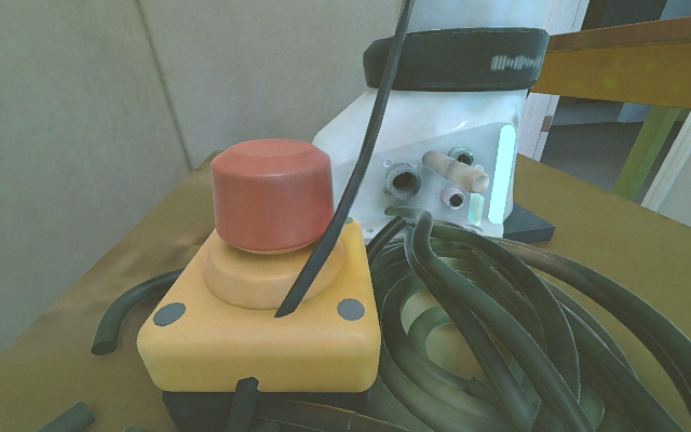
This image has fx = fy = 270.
**Question:** So how far away from us is the surface at (x=446, y=231) in this picture in cm?
**Answer:** About 17.5 centimeters

**Question:** In the actual world, the surface at (x=243, y=401) is how far from the surface at (x=446, y=231) in cm?
**Answer:** About 14.1 centimeters

**Question:** Length of the straight line joining the surface at (x=124, y=253) and the surface at (x=437, y=240) in cm?
**Answer:** About 23.2 centimeters

**Question:** What's the camera depth reading for the surface at (x=243, y=401) in cm?
**Answer:** About 8.3 centimeters

**Question:** Not the pixel distance, the real one: how far is the surface at (x=567, y=266) from the surface at (x=346, y=45) in cm?
**Answer:** About 72.0 centimeters

**Question:** Find how much deeper the surface at (x=437, y=240) is than the surface at (x=219, y=259) in this image. Measure in cm.
**Answer:** About 9.4 centimeters

